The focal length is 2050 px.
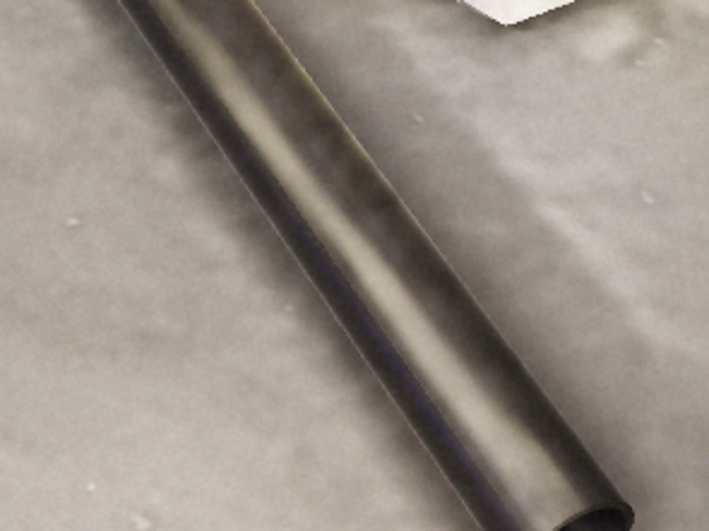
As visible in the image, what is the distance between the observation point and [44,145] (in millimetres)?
398

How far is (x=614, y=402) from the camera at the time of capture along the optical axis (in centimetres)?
34.6

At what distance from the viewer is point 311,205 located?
354 mm

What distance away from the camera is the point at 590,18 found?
39.7cm

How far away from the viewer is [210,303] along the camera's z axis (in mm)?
370

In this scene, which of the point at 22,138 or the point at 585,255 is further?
the point at 22,138

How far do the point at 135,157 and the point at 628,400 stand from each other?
4.29 inches

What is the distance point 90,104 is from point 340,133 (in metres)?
0.063

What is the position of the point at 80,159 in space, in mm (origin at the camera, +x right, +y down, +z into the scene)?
(-52, -20, 395)

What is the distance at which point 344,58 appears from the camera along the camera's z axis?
15.74 inches

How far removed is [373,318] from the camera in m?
0.340

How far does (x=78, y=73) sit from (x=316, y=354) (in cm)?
8.6

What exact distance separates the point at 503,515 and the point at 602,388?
0.134 ft

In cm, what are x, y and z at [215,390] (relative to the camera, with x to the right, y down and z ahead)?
(-2.4, 2.2, 35.9)

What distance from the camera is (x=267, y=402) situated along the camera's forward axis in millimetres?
356

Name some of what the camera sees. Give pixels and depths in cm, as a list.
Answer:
- dark tube (443,356): 33.1 cm
